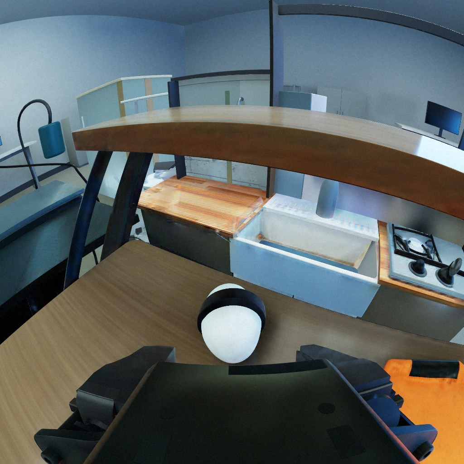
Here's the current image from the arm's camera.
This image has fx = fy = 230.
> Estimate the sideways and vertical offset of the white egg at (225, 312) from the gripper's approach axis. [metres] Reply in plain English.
The alignment correction needed for the white egg at (225, 312) in gripper coordinates is 0.005 m to the left and 0.017 m up.
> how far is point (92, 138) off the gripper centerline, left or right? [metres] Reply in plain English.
The sideways correction needed to align the end effector with point (92, 138) is 0.089 m to the left.
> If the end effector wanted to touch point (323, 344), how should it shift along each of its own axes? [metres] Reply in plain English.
In the end effector's own frame, reaching point (323, 344) takes a move of 0.059 m to the right, 0.014 m down and 0.043 m forward.
